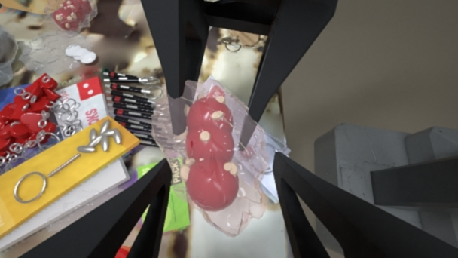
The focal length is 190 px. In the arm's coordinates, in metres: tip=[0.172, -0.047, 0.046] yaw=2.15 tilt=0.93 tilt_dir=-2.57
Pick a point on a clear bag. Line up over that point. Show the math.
Clear bag: pixel (62, 53)
Spot straight below the gripper: (221, 163)
Gap right in the image ≈ -0.222 m
Gap up in the image ≈ 0.179 m
Image right, in the arm's axes = (cos(yaw), sin(yaw)) = (cos(2.15), sin(2.15)) = (-0.547, 0.837)
Image up, in the arm's axes = (-sin(yaw), cos(yaw)) = (-0.837, -0.547)
Move = gap right · image right + gap up · image up = -0.222 · (-0.547, 0.837) + 0.179 · (-0.837, -0.547) = (-0.028, -0.284) m
Target = tip + move = (0.172, -0.047) + (-0.028, -0.284) = (0.144, -0.331) m
Length of the move = √((-0.028)² + (-0.284)²) = 0.285 m
Already lined up (within 0.02 m)? 0.285 ≥ 0.02, so no
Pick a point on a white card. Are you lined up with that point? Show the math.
White card: pixel (117, 169)
Spot straight below the gripper: (221, 163)
Gap right in the image ≈ -0.116 m
Gap up in the image ≈ 0.013 m (measured parallel to the ground, though from here the point appears below the landing spot)
Image right, in the arm's axes = (cos(yaw), sin(yaw)) = (cos(2.15), sin(2.15)) = (-0.547, 0.837)
Image up, in the arm's axes = (-sin(yaw), cos(yaw)) = (-0.837, -0.547)
Move = gap right · image right + gap up · image up = -0.116 · (-0.547, 0.837) + 0.013 · (-0.837, -0.547) = (0.053, -0.104) m
Target = tip + move = (0.172, -0.047) + (0.053, -0.104) = (0.225, -0.151) m
Length of the move = √(0.053² + (-0.104)²) = 0.117 m
Lined up (within 0.02 m)? 0.117 ≥ 0.02, so no
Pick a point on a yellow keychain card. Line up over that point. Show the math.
Yellow keychain card: pixel (38, 179)
Spot straight below the gripper: (221, 163)
Gap right in the image ≈ -0.194 m
Gap up in the image ≈ 0.004 m
Image right, in the arm's axes = (cos(yaw), sin(yaw)) = (cos(2.15), sin(2.15)) = (-0.547, 0.837)
Image up, in the arm's axes = (-sin(yaw), cos(yaw)) = (-0.837, -0.547)
Move = gap right · image right + gap up · image up = -0.194 · (-0.547, 0.837) + 0.004 · (-0.837, -0.547) = (0.103, -0.165) m
Target = tip + move = (0.172, -0.047) + (0.103, -0.165) = (0.275, -0.212) m
Length of the move = √(0.103² + (-0.165)²) = 0.195 m
Already lined up (within 0.02 m)? 0.195 ≥ 0.02, so no
